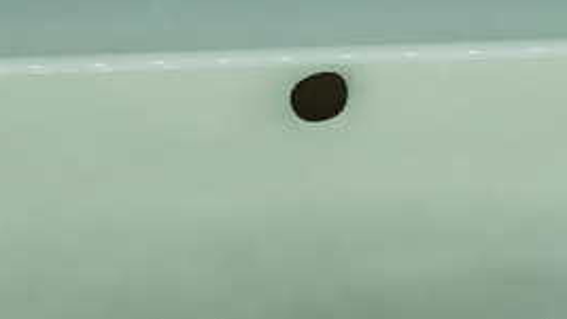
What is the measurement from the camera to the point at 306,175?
0.187m

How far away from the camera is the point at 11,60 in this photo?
0.180 m

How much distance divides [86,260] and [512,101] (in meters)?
0.082

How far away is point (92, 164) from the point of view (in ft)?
0.622

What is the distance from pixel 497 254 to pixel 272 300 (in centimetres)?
4.3

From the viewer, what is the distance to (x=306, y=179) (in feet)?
0.616

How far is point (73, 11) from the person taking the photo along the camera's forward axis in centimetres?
19.1

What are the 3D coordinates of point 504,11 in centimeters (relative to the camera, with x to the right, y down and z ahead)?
(3.7, -2.5, 17.8)

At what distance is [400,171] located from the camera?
0.185 m

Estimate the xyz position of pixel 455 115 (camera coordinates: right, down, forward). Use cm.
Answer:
(2.8, -0.7, 17.8)

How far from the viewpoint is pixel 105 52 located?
17.9 cm

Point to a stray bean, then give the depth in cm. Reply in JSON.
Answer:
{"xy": [330, 90], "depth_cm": 17.2}

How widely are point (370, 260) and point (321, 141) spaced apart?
0.027 metres

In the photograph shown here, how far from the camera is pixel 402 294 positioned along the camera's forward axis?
0.662 feet
